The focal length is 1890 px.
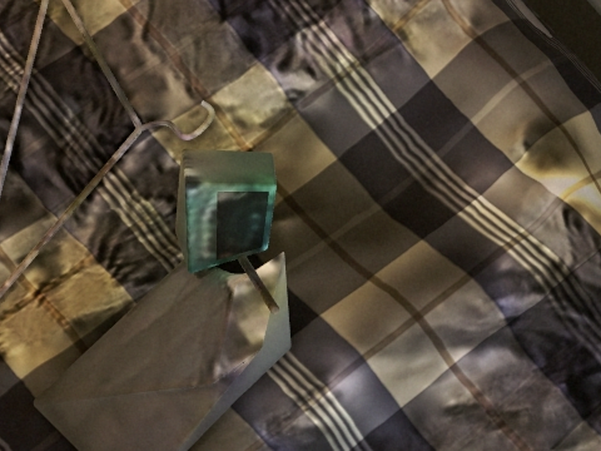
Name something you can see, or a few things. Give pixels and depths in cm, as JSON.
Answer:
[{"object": "hanger", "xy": [35, 253], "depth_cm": 218.5}, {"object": "green container", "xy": [231, 222], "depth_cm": 210.7}, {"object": "stick", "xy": [272, 305], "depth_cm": 200.6}]

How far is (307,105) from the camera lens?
229.7cm

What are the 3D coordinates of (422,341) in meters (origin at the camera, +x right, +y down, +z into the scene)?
(0.141, 0.133, 2.170)

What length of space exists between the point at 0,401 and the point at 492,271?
1.918 ft

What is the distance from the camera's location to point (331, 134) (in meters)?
2.295

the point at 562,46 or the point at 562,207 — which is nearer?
the point at 562,207

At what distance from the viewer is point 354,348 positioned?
2.151m

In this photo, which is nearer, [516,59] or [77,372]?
[77,372]

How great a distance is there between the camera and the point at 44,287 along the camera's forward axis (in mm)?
2184

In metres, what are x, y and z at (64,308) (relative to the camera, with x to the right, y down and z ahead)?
(-0.271, 0.096, 2.163)

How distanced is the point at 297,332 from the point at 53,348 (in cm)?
27.9

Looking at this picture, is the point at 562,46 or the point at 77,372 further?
the point at 562,46

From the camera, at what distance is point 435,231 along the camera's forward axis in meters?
2.239

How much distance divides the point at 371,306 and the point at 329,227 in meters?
0.129

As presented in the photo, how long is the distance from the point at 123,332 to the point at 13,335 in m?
0.127

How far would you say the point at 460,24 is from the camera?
231.1 centimetres

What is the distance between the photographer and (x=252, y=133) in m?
2.280

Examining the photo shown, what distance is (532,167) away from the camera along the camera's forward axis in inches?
88.63
